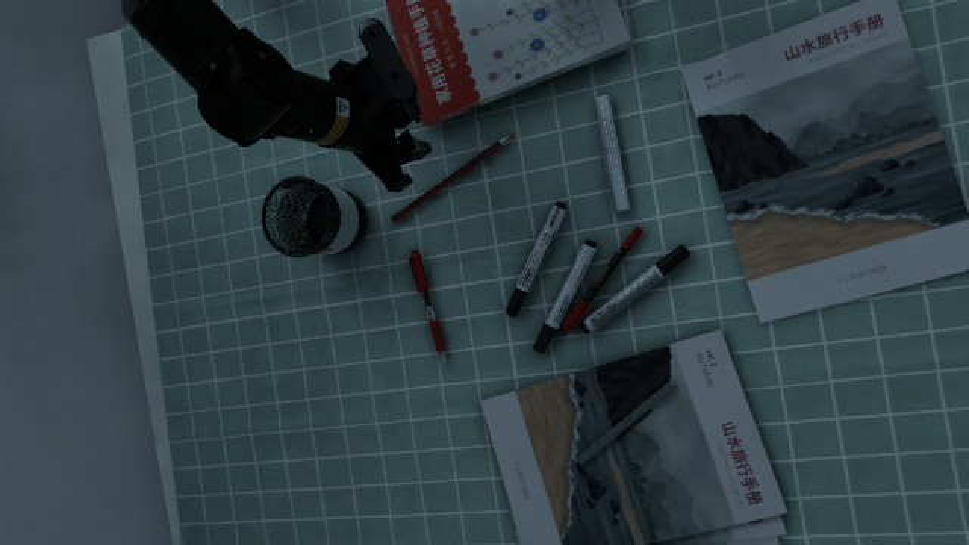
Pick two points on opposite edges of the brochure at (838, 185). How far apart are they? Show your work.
Physical span ≈ 28.5 cm
Edge pixels: (789, 27), (872, 295)
Apparent span = √((872 - 789)² + (295 - 27)²) = 281 px
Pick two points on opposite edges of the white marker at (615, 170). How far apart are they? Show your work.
Physical span ≈ 9.0 cm
Edge pixels: (608, 130), (623, 210)
Apparent span = √((623 - 608)² + (210 - 130)²) = 81 px
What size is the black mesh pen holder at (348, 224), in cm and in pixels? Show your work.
Physical span ≈ 12.4 cm
Edge pixels: (262, 216), (367, 216)
Apparent span = 367 - 262 = 105 px
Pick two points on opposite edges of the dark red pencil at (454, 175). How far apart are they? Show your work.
Physical span ≈ 18.0 cm
Edge pixels: (392, 220), (513, 134)
Apparent span = √((513 - 392)² + (220 - 134)²) = 148 px
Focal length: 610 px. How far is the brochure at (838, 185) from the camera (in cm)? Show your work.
Depth = focal length · physical span / apparent span = 610 · 28.5 / 281 = 61.9 cm
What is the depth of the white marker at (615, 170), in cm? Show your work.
Depth = focal length · physical span / apparent span = 610 · 9.0 / 81 = 67.8 cm
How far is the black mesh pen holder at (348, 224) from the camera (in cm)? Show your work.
Depth = focal length · physical span / apparent span = 610 · 12.4 / 105 = 72.0 cm
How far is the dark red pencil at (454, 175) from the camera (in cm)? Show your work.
Depth = focal length · physical span / apparent span = 610 · 18.0 / 148 = 74.2 cm
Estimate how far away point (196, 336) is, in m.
0.86
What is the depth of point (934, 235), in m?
0.60
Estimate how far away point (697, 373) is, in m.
0.65
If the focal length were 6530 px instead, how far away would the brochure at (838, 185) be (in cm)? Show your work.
Depth = focal length · physical span / apparent span = 6530 · 28.5 / 281 = 662.3 cm
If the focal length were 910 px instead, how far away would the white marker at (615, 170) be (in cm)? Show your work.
Depth = focal length · physical span / apparent span = 910 · 9.0 / 81 = 101.1 cm
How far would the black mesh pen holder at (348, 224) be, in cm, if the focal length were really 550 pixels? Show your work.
Depth = focal length · physical span / apparent span = 550 · 12.4 / 105 = 65.0 cm
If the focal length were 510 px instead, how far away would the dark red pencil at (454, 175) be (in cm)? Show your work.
Depth = focal length · physical span / apparent span = 510 · 18.0 / 148 = 62.0 cm
